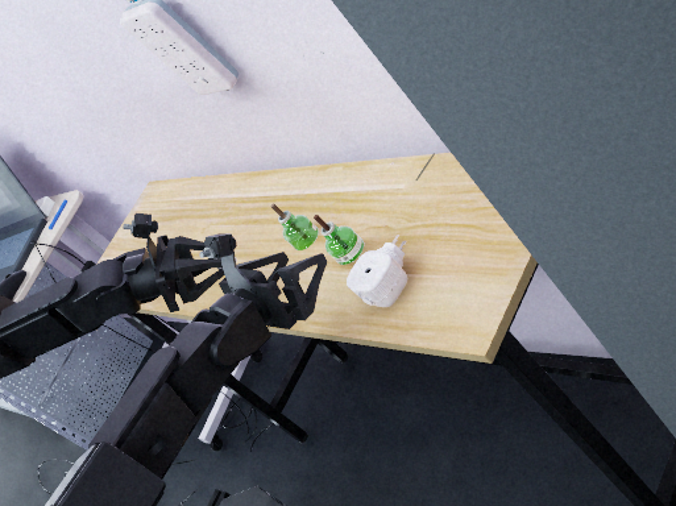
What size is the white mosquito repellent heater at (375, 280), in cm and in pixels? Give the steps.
Real span: about 8.0 cm
Edge pixels: (361, 297), (402, 251)
Span in the image = sqrt((402 - 361)^2 + (297 - 251)^2) = 62 px
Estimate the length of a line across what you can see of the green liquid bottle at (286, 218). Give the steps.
Real span: about 8.5 cm
Edge pixels: (272, 204), (312, 244)
Span in the image = sqrt((312 - 272)^2 + (244 - 204)^2) = 57 px
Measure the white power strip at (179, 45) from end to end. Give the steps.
Real span: about 18.1 cm
Edge pixels: (133, 5), (229, 89)
Span in the image = sqrt((229 - 133)^2 + (89 - 5)^2) = 128 px
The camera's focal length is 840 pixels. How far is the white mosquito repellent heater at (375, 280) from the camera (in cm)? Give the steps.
Depth = focal length * real span / span in the image = 840 * 8.0 / 62 = 108.4 cm
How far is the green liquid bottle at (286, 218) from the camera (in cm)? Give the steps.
Depth = focal length * real span / span in the image = 840 * 8.5 / 57 = 125.3 cm
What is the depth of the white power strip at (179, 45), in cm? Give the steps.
Depth = focal length * real span / span in the image = 840 * 18.1 / 128 = 118.8 cm
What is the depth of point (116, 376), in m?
2.681
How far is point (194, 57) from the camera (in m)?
1.217
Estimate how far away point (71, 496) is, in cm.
80.5
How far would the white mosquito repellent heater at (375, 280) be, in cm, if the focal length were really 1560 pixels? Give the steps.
Depth = focal length * real span / span in the image = 1560 * 8.0 / 62 = 201.3 cm
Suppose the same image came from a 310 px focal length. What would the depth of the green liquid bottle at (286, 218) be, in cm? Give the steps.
Depth = focal length * real span / span in the image = 310 * 8.5 / 57 = 46.2 cm
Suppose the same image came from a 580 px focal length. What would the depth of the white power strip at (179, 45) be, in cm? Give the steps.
Depth = focal length * real span / span in the image = 580 * 18.1 / 128 = 82.0 cm
